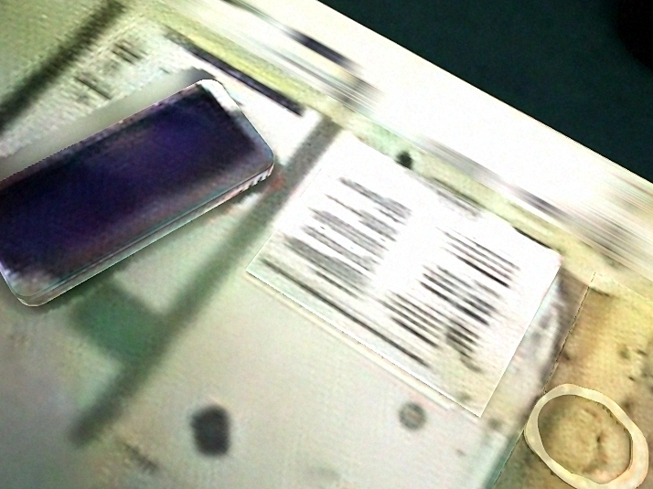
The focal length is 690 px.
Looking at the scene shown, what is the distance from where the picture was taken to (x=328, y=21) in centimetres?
35.8

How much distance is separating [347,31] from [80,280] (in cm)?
18.3

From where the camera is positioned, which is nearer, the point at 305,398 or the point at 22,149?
the point at 305,398

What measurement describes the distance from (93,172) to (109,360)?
0.083 metres

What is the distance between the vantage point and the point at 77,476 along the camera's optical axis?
258 millimetres

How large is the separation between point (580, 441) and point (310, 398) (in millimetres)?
108

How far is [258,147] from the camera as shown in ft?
1.020

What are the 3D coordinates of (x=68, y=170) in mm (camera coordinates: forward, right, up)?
(300, -113, 32)

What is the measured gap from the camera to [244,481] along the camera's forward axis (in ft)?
0.857

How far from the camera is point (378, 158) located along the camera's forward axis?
0.323 meters

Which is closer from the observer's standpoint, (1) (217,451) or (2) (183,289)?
(1) (217,451)

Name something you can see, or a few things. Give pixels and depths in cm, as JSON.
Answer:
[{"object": "white printed paper sheet", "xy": [366, 280], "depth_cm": 29.7}, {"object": "dark purple phone", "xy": [129, 208], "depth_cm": 29.4}]

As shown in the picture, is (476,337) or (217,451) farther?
(476,337)

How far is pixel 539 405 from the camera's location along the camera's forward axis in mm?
276

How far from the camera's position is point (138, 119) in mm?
314

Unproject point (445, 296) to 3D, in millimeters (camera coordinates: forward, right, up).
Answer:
(296, 51, -22)

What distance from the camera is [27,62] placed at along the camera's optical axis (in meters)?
0.336
